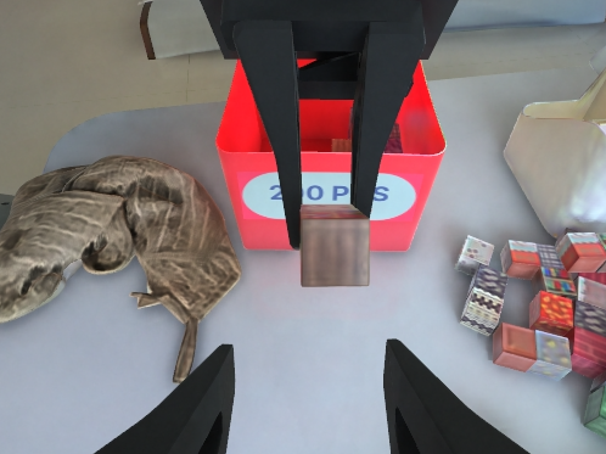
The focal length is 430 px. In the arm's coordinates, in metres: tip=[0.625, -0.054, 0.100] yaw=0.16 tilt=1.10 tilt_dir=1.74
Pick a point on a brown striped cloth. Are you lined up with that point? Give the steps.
Brown striped cloth: at (146, 194)
Spot straight below the gripper: below the picture
Offset right in the picture ~ -0.135 m
Offset up in the picture ~ 0.182 m
Picture right, in the arm's axes = (cos(yaw), sin(yaw)) = (cos(0.16), sin(0.16)) = (0.987, 0.159)
Picture up, in the arm's axes = (-sin(yaw), cos(yaw)) = (-0.159, 0.987)
Move = offset right * picture right + offset up * picture up = -0.135 * (0.987, 0.159) + 0.182 * (-0.159, 0.987) = (-0.162, 0.158) m
New position = tip + move = (0.625, -0.054) + (-0.162, 0.158) = (0.463, 0.104) m
Distance to move = sqrt((-0.162)**2 + 0.158**2) = 0.226 m
Lined up (within 0.02 m)? 0.226 >= 0.02, so no
